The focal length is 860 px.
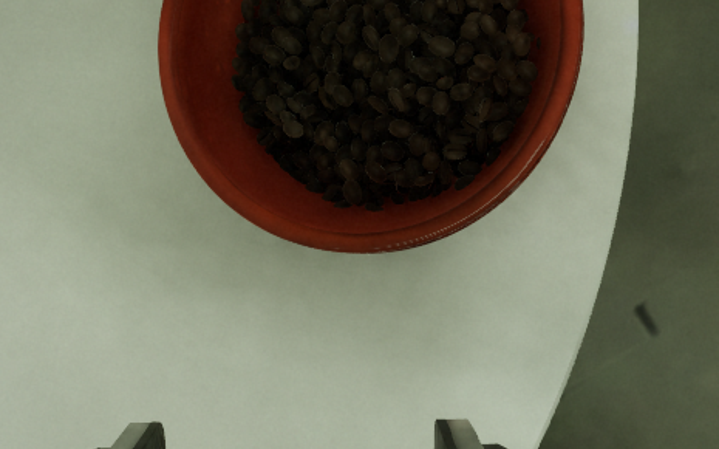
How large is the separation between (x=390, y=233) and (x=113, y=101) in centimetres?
18.1

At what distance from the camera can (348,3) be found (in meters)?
0.363

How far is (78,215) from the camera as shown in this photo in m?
0.430

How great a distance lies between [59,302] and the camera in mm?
433

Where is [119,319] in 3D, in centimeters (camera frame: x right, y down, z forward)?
(-11.9, 4.7, 42.4)

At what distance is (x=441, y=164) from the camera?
0.344 metres

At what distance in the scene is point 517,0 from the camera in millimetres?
340

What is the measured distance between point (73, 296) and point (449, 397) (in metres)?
0.194

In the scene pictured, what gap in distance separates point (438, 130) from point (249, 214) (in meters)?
0.082

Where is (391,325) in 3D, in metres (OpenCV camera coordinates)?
(0.015, 0.046, 0.392)

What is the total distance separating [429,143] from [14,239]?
230 millimetres

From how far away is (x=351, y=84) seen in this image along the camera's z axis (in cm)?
35.9

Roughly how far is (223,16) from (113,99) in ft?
0.298

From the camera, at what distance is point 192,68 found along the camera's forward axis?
1.160ft

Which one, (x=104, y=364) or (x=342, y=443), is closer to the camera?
(x=342, y=443)

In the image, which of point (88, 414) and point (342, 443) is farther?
point (88, 414)

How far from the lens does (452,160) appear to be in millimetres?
349

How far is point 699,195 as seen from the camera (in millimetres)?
1063

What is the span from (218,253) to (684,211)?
0.805 meters

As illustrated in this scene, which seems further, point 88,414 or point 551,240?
point 88,414

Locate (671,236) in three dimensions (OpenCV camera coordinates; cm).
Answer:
(38.5, 1.4, 107.0)
